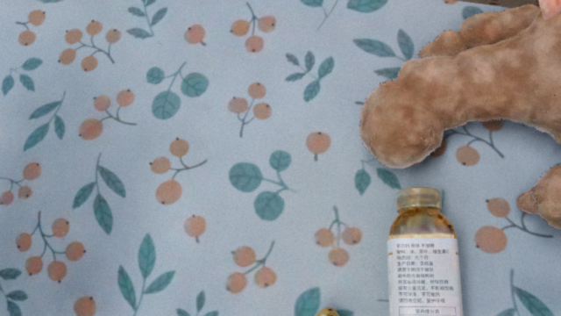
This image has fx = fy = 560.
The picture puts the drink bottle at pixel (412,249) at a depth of 47.3 centimetres.
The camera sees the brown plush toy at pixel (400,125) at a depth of 49.5 centimetres.
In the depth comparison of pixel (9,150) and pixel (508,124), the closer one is pixel (508,124).
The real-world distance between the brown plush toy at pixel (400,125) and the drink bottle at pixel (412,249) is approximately 10.9 centimetres.
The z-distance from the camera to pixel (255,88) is 61.2 centimetres.
